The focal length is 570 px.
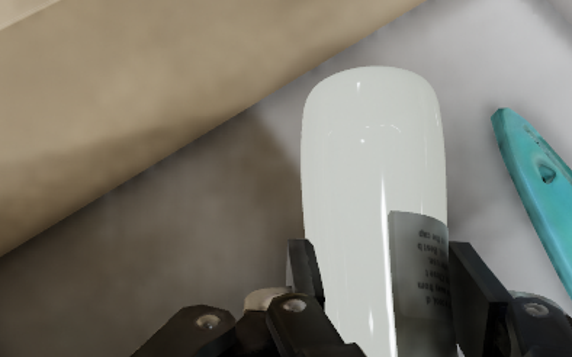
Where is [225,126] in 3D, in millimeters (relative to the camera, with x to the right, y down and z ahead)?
(-22, -19, 207)

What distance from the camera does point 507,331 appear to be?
127 millimetres

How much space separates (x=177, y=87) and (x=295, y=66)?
55 mm

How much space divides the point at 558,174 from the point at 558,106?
33 mm

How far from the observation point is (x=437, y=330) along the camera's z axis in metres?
0.143

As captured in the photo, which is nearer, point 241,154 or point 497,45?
point 241,154

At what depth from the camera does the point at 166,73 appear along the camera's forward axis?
156mm

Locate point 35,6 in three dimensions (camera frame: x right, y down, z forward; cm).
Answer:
(-4.9, -3.3, 10.8)

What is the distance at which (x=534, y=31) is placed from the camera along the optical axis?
22.9cm

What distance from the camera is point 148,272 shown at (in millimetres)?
189

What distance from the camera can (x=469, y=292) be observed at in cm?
14.6

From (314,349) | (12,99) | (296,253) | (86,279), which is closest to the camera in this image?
(314,349)

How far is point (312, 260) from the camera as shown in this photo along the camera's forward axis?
5.91 inches

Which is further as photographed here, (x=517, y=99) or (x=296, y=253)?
(x=517, y=99)

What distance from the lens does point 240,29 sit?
0.526ft

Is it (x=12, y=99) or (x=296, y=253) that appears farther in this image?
(x=296, y=253)

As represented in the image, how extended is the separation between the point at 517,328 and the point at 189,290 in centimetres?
10.6

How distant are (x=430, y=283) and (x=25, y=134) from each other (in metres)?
0.109

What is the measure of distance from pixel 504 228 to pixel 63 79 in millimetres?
152

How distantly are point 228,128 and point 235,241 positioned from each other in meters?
0.042

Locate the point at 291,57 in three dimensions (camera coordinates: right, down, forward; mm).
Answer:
(2, -42, 197)

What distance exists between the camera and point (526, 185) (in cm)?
19.8

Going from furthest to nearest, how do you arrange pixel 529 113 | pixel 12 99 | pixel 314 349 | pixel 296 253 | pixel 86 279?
pixel 529 113
pixel 86 279
pixel 296 253
pixel 12 99
pixel 314 349
